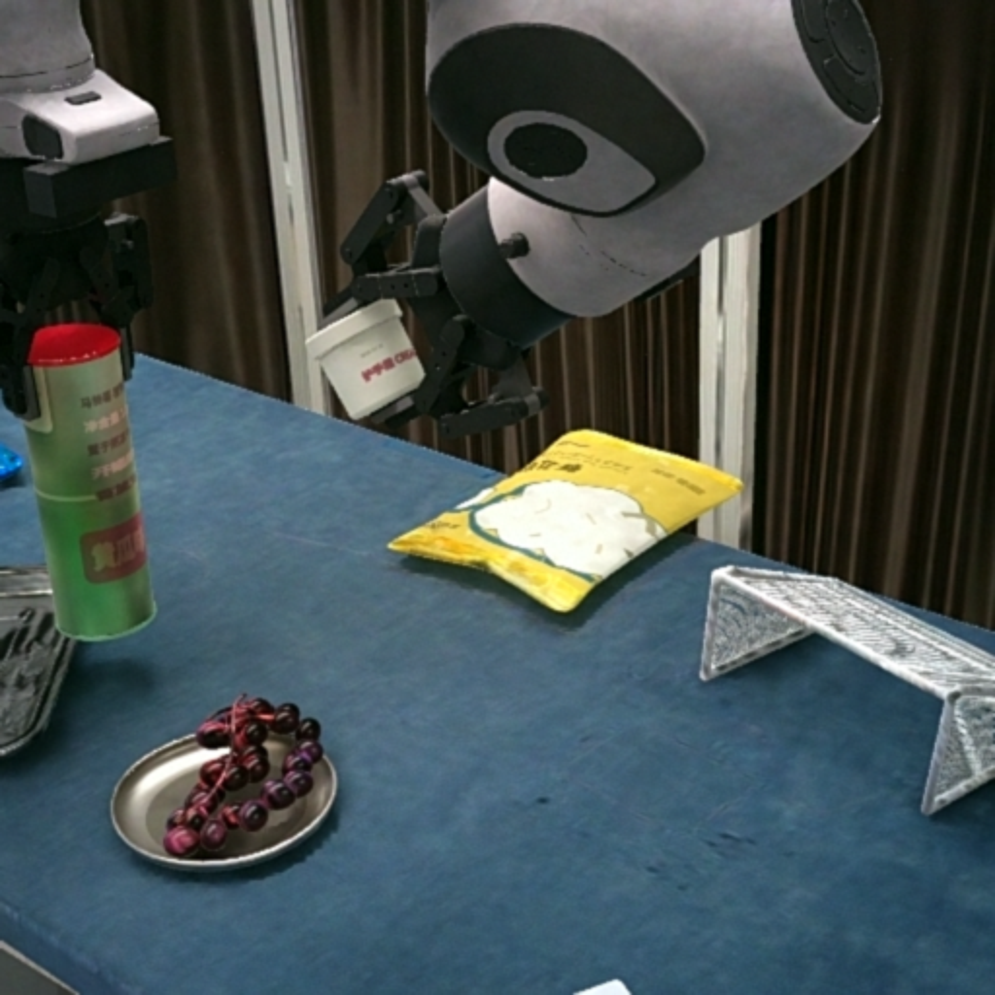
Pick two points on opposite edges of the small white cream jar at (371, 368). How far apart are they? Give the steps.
Real span ≈ 4.7 cm
Edges: (334, 388), (413, 348)
Span in pixels = √((413 − 334)² + (388 − 348)²) = 89 px
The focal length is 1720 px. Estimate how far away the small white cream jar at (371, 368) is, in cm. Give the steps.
Depth = focal length × real span / span in pixels = 1720 × 4.7 / 89 = 90.8 cm
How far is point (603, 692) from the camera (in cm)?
114.4
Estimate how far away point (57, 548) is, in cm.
112.1
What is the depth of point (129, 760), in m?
1.099
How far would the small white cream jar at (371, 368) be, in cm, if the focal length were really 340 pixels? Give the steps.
Depth = focal length × real span / span in pixels = 340 × 4.7 / 89 = 18.0 cm
